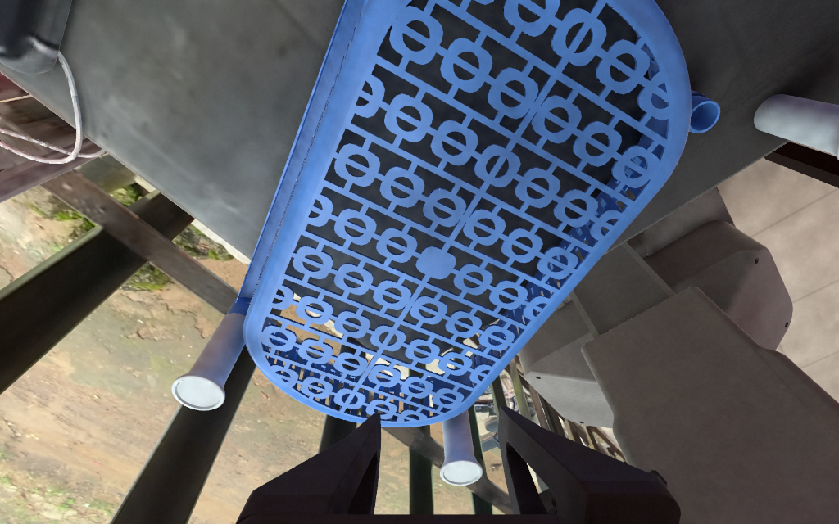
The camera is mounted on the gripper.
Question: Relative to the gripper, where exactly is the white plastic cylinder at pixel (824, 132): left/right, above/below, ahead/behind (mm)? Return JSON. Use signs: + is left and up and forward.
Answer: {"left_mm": -201, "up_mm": 117, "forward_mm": 76}

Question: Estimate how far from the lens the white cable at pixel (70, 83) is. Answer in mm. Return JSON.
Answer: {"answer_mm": 234}

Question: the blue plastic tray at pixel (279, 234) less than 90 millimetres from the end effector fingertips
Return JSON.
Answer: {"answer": false}

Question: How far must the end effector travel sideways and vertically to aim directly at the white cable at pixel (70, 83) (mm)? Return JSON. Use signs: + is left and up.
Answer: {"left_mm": 210, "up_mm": 146}

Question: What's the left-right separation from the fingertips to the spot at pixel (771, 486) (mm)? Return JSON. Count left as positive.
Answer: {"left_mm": -283}

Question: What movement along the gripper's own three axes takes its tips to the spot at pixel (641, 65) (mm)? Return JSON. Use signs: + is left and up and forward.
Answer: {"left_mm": -91, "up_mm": 144, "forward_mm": 55}

